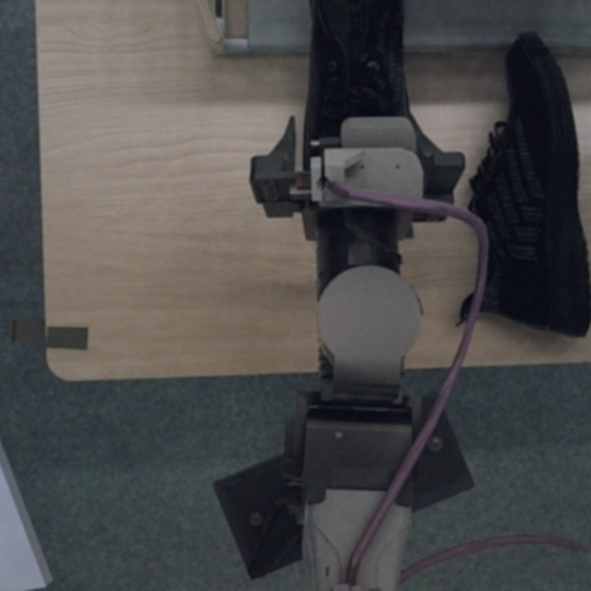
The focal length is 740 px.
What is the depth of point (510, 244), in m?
0.650
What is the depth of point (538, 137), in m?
0.624
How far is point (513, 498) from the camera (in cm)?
134.2
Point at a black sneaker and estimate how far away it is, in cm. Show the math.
Position in the image: (549, 291)
Opposite edges: (511, 45), (536, 329)
Size in the image = √((536 - 511)² + (329 - 45)²) = 285 px
Physical size ≈ 25.4 cm
Distance = focal length · physical size / size in the image = 740 · 25.4 / 285 = 66.0 cm
